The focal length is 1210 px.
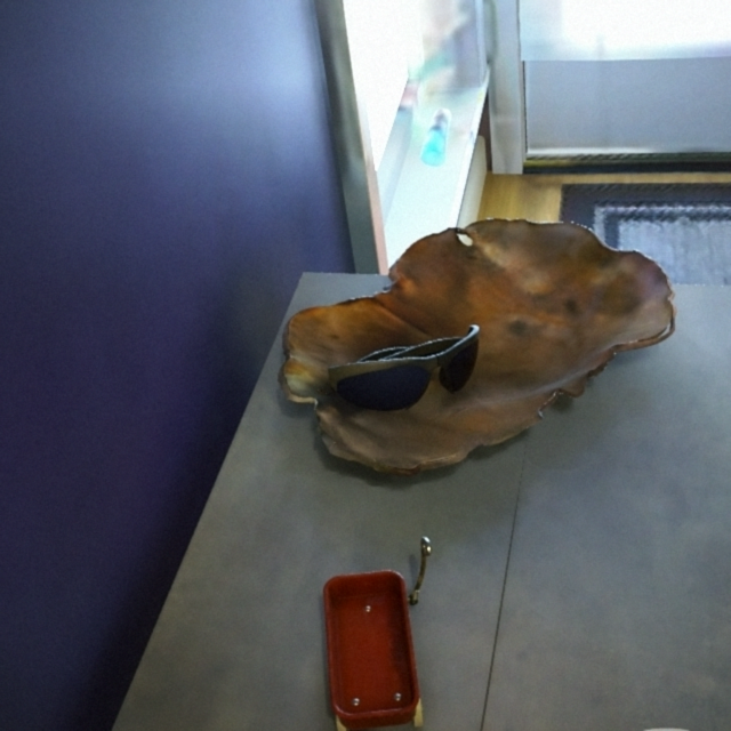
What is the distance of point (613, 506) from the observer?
0.822 metres

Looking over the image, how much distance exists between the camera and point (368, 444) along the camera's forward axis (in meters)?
0.833

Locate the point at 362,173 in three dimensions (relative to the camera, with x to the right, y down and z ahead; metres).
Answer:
(-0.003, -0.218, 1.373)

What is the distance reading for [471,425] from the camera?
2.703ft

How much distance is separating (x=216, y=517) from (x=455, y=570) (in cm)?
17.7

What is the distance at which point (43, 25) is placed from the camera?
687mm

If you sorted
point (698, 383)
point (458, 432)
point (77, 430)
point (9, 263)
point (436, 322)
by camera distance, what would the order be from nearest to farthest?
point (9, 263) → point (77, 430) → point (458, 432) → point (698, 383) → point (436, 322)

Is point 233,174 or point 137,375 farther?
point 233,174

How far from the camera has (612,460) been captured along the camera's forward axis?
0.854 m

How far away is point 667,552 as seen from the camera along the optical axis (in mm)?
787

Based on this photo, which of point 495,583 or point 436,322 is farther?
point 436,322

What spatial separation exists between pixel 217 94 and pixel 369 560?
402mm

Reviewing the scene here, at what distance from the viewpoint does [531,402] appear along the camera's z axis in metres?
0.848

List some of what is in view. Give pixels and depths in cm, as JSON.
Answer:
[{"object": "dark sunglasses", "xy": [385, 376], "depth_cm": 86.5}, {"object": "brown decorative bowl", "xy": [593, 292], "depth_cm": 96.2}, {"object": "red toy cart", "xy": [375, 693], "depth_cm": 70.2}]

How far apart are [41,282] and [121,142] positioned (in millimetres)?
144

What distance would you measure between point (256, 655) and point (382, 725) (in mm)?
113

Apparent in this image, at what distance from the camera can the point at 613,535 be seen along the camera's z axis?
0.803 m

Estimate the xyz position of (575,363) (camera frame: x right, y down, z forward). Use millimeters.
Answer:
(157, -1, 909)
